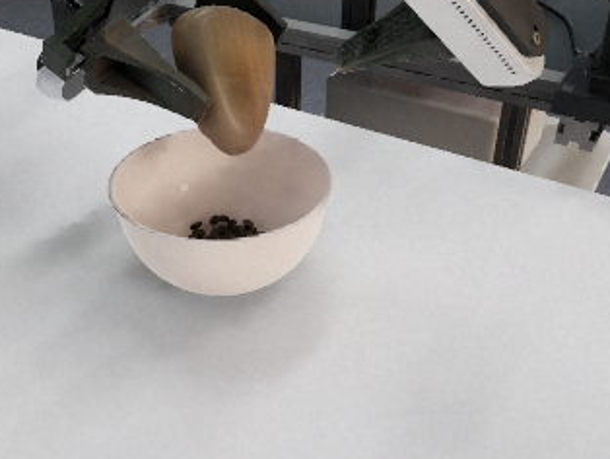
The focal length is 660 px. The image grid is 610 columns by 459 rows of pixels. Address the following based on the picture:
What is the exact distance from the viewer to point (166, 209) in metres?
0.48

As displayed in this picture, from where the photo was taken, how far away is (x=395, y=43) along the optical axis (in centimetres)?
37.7

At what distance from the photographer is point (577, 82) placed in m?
0.57

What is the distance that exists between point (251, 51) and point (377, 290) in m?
0.18

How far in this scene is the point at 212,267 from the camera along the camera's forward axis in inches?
15.19

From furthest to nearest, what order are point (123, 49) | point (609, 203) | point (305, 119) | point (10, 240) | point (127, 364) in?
point (305, 119) → point (609, 203) → point (10, 240) → point (127, 364) → point (123, 49)

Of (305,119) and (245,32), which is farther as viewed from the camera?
(305,119)

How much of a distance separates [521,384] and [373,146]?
28.4 cm

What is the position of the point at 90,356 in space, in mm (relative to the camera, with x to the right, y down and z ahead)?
(-127, 73, 394)

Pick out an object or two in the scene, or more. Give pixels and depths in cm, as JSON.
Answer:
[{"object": "beige bowl", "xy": [269, 177], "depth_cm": 49.5}, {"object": "brown bowl", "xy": [236, 45], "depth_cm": 39.7}]

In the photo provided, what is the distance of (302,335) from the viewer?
41.7 cm

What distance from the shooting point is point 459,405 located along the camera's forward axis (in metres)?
0.38

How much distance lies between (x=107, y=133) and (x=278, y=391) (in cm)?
35.6

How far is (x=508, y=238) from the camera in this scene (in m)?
0.51

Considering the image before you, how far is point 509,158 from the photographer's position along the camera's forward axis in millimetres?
856

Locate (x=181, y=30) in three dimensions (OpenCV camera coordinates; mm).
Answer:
(-75, -121, 381)

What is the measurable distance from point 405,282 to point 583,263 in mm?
130

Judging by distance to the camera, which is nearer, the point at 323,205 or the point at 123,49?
the point at 123,49
